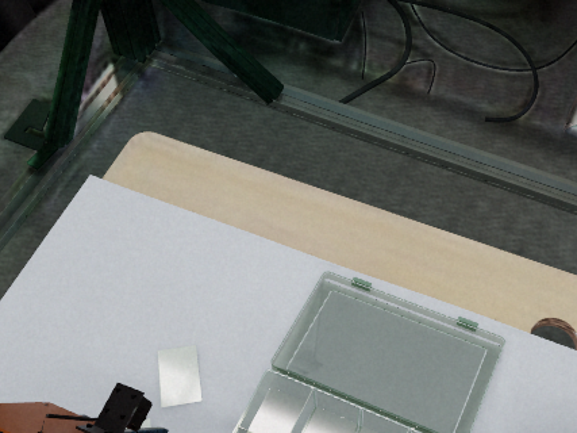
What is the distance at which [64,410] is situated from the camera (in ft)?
2.197

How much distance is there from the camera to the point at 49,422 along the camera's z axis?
2.051 feet

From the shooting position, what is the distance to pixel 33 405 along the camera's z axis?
0.665m

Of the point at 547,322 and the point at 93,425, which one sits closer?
the point at 93,425

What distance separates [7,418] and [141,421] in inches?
3.65

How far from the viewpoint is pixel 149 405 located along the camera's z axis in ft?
2.121

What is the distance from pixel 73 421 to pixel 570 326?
53.5 cm

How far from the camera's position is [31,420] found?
0.622 metres

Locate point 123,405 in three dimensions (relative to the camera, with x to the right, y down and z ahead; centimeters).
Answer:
(-11.9, 13.6, 63.8)

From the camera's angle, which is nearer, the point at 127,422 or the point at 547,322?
the point at 127,422

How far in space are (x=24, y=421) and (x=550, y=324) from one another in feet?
1.864

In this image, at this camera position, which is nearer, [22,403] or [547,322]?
[22,403]

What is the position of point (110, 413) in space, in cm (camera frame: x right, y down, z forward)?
(-12.9, 14.2, 63.9)

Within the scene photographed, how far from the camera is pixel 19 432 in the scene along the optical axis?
58.5 cm

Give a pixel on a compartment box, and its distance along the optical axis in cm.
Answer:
(335,333), 89.3 cm

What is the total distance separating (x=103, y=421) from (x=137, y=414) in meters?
0.024

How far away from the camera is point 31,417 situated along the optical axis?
0.629 metres

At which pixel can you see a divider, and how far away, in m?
[184,364], 0.895 m

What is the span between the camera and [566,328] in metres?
0.934
